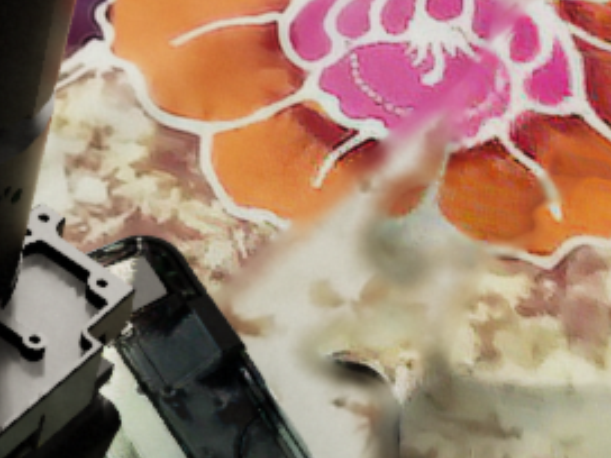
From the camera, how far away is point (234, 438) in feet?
2.932

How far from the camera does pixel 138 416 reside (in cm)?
89.6

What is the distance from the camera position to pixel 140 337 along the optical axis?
2.977 feet

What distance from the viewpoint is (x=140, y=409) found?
0.897 m
